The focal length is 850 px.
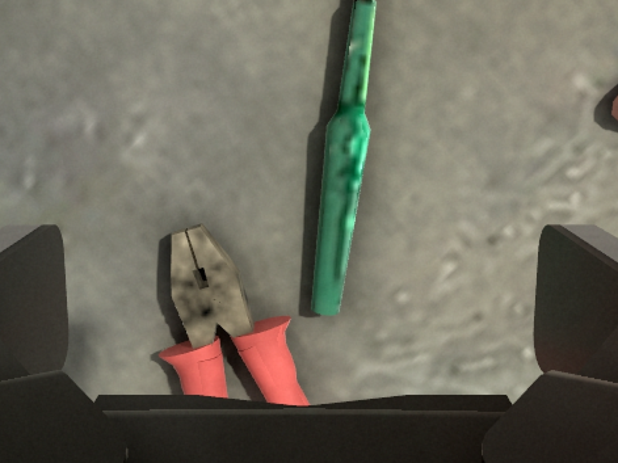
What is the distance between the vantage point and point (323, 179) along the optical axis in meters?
0.31

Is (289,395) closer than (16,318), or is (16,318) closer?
(16,318)

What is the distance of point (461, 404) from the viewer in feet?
0.20

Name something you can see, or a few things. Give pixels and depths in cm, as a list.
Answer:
- red handled pliers [198, 374]: 32.2 cm
- green screwdriver [335, 180]: 30.2 cm

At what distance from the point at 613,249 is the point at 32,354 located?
0.08 m

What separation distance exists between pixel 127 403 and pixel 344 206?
0.24 metres

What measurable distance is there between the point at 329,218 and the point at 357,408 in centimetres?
24.6

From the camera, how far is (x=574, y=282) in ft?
0.37

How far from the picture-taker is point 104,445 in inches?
1.38

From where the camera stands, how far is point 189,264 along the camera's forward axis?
0.31 meters

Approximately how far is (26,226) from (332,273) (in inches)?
7.84

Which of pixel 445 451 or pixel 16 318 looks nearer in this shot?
pixel 445 451

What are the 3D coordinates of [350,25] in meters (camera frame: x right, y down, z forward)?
(0.014, -0.071, 0.292)

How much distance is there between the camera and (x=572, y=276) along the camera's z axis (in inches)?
4.42

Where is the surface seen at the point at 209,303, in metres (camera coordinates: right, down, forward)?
(-0.037, 0.027, 0.316)

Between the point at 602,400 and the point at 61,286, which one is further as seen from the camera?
the point at 61,286

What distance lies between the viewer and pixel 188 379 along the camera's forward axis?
1.061 ft

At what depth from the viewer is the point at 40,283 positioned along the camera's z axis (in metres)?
0.12
